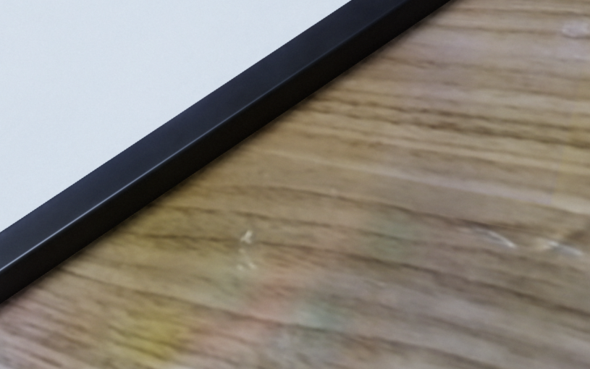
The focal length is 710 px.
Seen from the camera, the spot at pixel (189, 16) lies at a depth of 9.3 inches.
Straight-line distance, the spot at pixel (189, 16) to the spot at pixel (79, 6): 1.8 inches.
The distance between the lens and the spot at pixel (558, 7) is 8.3 inches.
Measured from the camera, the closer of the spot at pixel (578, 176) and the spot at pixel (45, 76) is the spot at pixel (578, 176).
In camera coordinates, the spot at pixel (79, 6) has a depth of 10.1 inches.
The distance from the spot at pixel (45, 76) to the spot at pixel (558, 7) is 6.5 inches.
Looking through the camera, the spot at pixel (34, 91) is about 9.4 inches away.
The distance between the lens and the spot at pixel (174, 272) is 7.8 inches.
